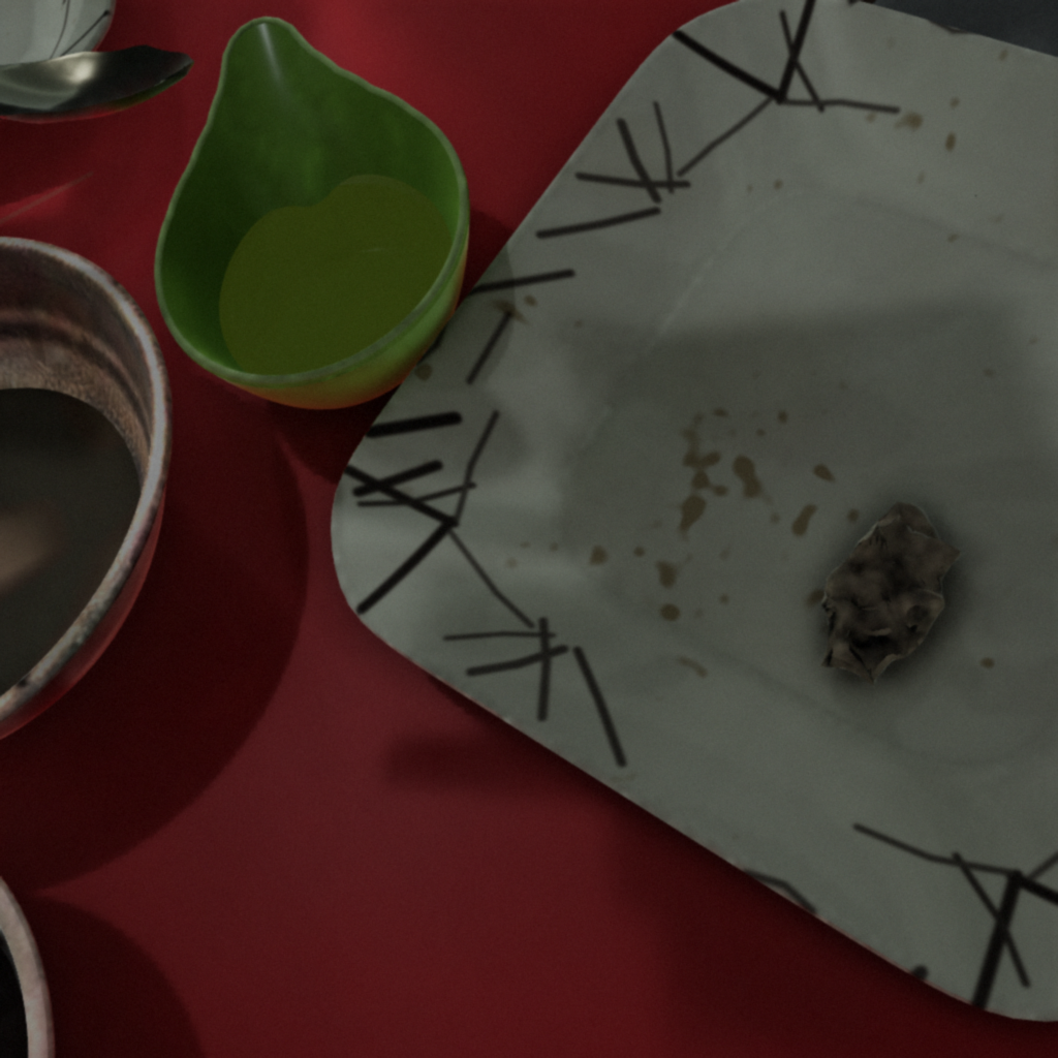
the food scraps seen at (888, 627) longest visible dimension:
40 mm
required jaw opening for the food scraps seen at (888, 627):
23 mm
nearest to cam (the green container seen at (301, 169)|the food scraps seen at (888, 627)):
The food scraps
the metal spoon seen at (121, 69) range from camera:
258 mm
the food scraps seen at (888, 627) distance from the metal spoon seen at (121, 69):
201 mm
